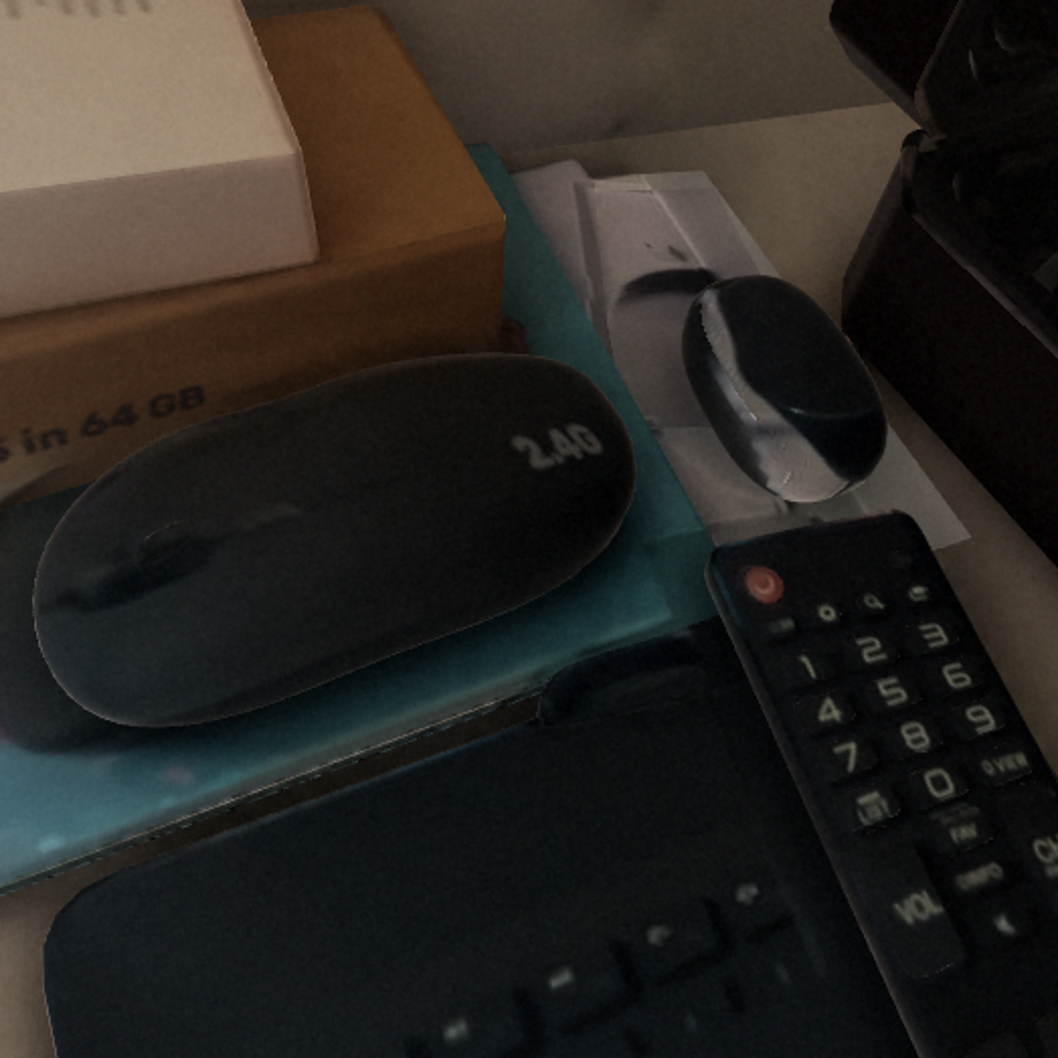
The distance of the black computer mouse @ (403, 502) from the black remote control @ (949, 777) is about 106 millimeters.
A grasp on the black computer mouse @ (403, 502) requires a jaw opening of about 51 millimeters.
The overall length of the black computer mouse @ (403, 502) works out to 104 millimeters.
The distance between the camera and the black remote control @ (949, 777) comes out to 156 millimeters.
